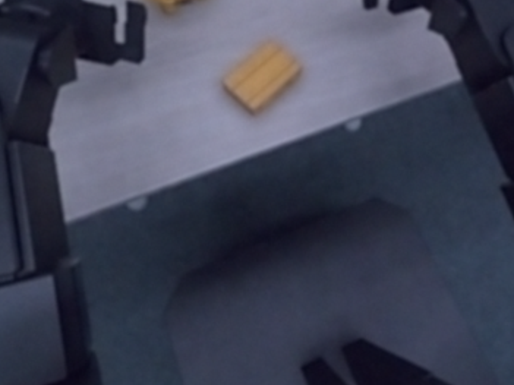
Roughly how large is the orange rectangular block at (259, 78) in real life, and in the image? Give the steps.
Actual span: about 11.0 cm
Edges: (235, 100), (288, 53)
Span in the image = sqrt((288 - 235)^2 + (100 - 53)^2) = 71 px
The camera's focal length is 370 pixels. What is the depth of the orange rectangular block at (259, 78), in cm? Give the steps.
Depth = focal length * actual span / span in the image = 370 * 11.0 / 71 = 57.3 cm
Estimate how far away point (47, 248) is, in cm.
30.4
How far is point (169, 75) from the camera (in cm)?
57.7
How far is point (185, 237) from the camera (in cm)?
109.7
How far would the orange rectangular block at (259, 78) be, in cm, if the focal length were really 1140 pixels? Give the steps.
Depth = focal length * actual span / span in the image = 1140 * 11.0 / 71 = 176.6 cm
